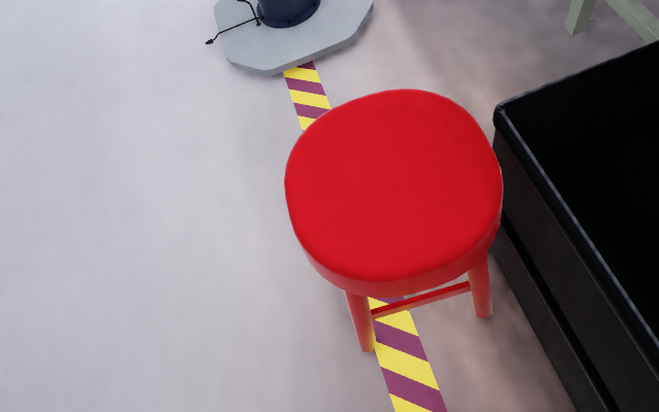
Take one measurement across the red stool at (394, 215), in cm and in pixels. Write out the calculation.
Physical size ≈ 27.4 cm
Opposite edges: (298, 243), (503, 184)
Size in the image = √((503 − 298)² + (243 − 184)²) = 213 px
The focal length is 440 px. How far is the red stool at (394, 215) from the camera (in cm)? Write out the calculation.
Distance = focal length × physical size ÷ size in the image = 440 × 27.4 ÷ 213 = 56.6 cm
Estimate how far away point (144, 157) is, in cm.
133.2
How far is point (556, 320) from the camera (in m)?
0.715
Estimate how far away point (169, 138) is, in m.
1.344
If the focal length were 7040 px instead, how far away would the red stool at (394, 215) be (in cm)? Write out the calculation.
Distance = focal length × physical size ÷ size in the image = 7040 × 27.4 ÷ 213 = 905.6 cm
